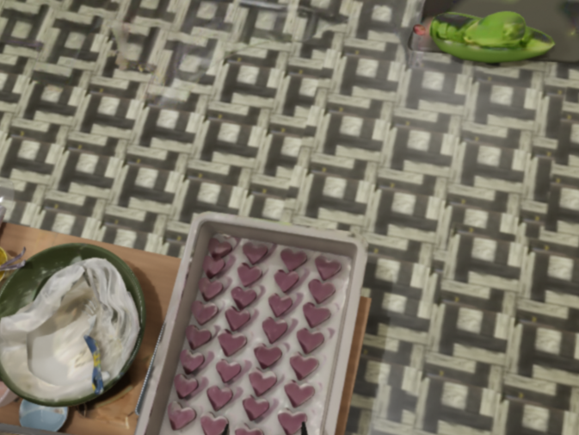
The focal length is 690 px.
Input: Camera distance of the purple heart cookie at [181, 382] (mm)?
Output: 1162 mm
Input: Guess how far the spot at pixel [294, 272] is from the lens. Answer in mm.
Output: 1194 mm
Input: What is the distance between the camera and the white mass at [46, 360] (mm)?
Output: 1172 mm
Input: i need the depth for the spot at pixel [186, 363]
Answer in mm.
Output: 1171 mm
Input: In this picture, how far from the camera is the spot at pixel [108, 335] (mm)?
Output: 1165 mm
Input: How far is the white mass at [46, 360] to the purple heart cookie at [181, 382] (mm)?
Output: 233 mm
